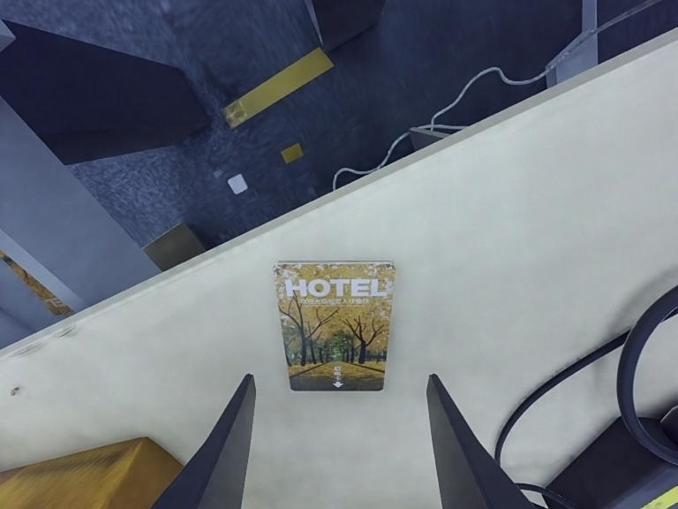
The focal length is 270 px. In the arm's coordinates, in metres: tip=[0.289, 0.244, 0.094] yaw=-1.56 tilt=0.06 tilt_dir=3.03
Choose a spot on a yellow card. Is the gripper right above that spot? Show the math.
Yellow card: at (335, 330)
Going straight down, the gripper lands at: (341, 341)
Gap right in the picture ≈ -0.003 m
Gap up in the picture ≈ 0.008 m
Picture right, in the arm's axes = (cos(yaw), sin(yaw)) = (cos(-1.56), sin(-1.56)) = (0.011, -1.000)
Picture up, in the arm's axes = (-sin(yaw), cos(yaw)) = (1.000, 0.011)
Move = gap right * picture right + gap up * picture up = -0.003 * (0.011, -1.000) + 0.008 * (1.000, 0.011) = (0.008, 0.003) m
Target = tip + move = (0.289, 0.244) + (0.008, 0.003) = (0.297, 0.247) m
Length of the move = sqrt(0.008^2 + 0.003^2) = 0.009 m
Lined up (within 0.02 m)? 0.009 < 0.02, so yes
